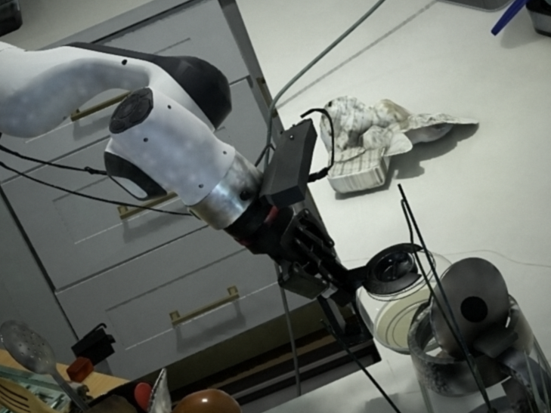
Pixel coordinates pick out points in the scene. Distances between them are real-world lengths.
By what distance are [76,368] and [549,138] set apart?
83.7 centimetres

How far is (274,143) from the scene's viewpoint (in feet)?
12.608

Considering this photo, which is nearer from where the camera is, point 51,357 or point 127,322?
point 51,357

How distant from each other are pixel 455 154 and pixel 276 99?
0.404 metres

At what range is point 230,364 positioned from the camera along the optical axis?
165.19 inches

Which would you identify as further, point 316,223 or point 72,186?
point 72,186

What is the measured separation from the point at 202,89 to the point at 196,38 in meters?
1.394

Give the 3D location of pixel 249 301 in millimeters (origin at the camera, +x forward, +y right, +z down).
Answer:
(4016, -53, 197)

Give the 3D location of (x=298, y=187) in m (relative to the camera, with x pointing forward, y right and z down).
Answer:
(2.202, 0.026, -0.021)

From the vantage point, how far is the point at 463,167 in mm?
2773

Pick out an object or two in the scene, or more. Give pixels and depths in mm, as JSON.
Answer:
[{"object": "metal skimmer", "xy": [10, 325], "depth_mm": 2339}, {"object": "slotted wooden spoon", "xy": [13, 400], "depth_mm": 2267}]

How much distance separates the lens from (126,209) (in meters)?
3.846

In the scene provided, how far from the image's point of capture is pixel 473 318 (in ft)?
6.651

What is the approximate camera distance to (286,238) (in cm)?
230.0

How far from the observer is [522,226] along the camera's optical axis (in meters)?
2.601

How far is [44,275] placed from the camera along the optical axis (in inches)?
154.32

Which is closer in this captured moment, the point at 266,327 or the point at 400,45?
the point at 400,45

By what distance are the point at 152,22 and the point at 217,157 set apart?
1465 millimetres
